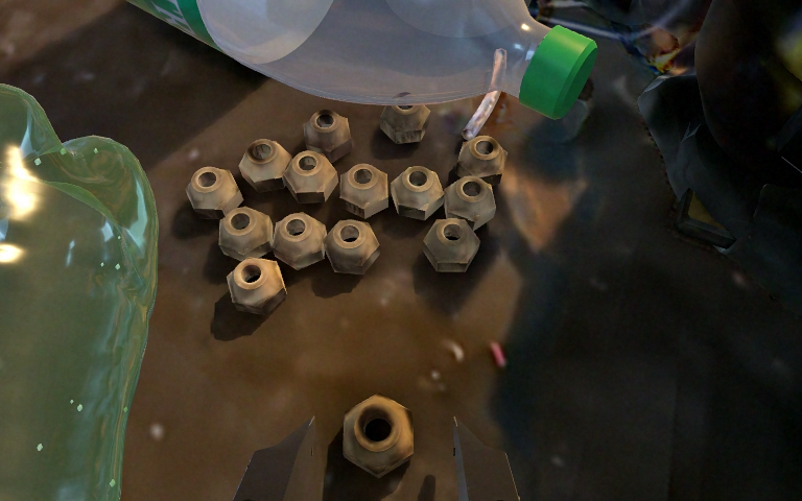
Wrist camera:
The small whitish tube sideways from the fingers: how far? Tell me briefly.
It's 38 mm right.

How far does the spot at pixel 724,49 sit to either side of the jaws? Tell me briefly.
About 123 mm right, I think.

Align with the small brass nut @ 437,245: left or right? Tell me briefly.
Right for the small brass nut @ 437,245.

What planar move lines the claw up with the spot at pixel 160,13, no forward motion? Tell me briefly.
You'd go 98 mm left and 147 mm up.

Looking at the wrist camera feed, what's the up/down separation between the small brass nut @ 437,245 and the gripper's pointing line? Tell me briefly.
Roughly 53 mm up.

In which lateral direction, left or right, does the spot at pixel 257,261 sit relative to the gripper? Tell me briefly.
Going by the photo, left.

